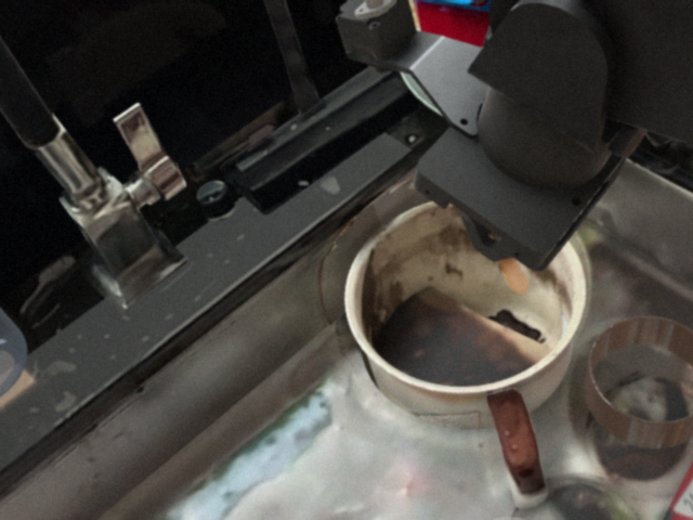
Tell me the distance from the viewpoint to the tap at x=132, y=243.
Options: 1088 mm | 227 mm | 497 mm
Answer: 497 mm
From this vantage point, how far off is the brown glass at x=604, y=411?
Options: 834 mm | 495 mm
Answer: 495 mm
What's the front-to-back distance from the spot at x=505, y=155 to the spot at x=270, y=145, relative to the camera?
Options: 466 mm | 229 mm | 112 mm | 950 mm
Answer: 229 mm
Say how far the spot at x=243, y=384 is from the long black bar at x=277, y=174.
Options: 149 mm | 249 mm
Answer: 149 mm
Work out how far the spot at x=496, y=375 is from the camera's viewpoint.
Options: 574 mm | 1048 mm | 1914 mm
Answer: 574 mm
